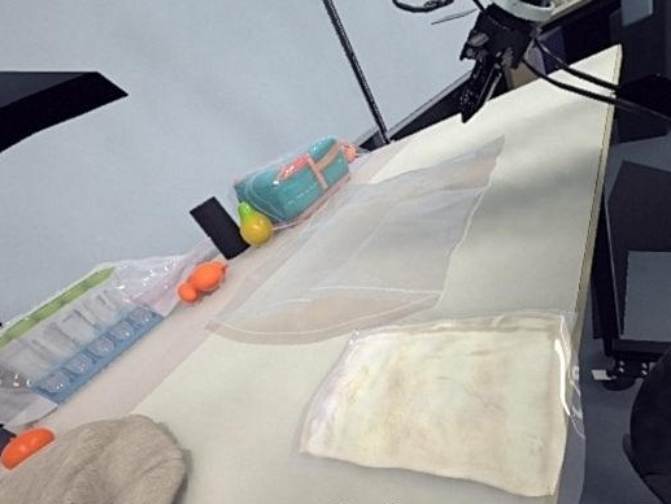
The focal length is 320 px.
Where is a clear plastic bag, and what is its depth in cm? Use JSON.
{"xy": [329, 286], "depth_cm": 25.8}
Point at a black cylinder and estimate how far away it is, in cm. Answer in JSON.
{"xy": [232, 238], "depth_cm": 69.5}
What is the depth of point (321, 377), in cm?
23.8
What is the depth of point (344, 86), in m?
1.354
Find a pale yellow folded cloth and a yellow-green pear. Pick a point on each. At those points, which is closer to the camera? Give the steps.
Pale yellow folded cloth: pixel (493, 385), depth ≈ 15.0 cm
Yellow-green pear: pixel (249, 220), depth ≈ 65.0 cm
Comparison: 15.0 < 65.0
Closer: pale yellow folded cloth
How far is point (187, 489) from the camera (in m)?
0.213
